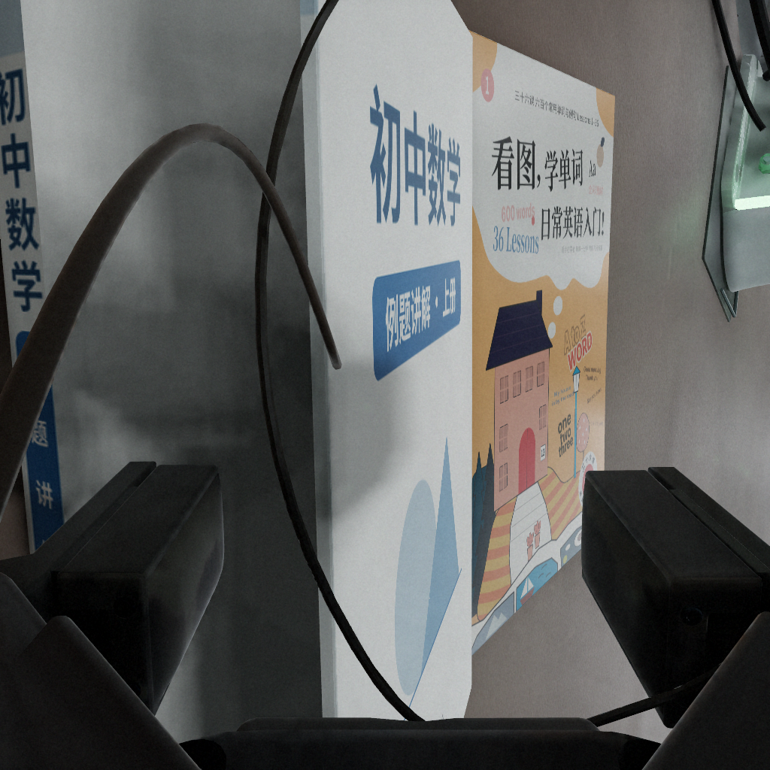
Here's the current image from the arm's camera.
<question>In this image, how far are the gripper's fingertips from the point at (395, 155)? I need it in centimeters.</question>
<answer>about 7.2 centimeters</answer>
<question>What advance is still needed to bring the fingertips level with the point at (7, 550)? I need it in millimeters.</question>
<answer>about 9 millimeters</answer>
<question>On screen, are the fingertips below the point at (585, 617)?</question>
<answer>no</answer>
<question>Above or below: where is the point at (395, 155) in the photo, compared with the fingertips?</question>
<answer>above</answer>
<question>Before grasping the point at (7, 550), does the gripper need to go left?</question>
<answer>yes</answer>
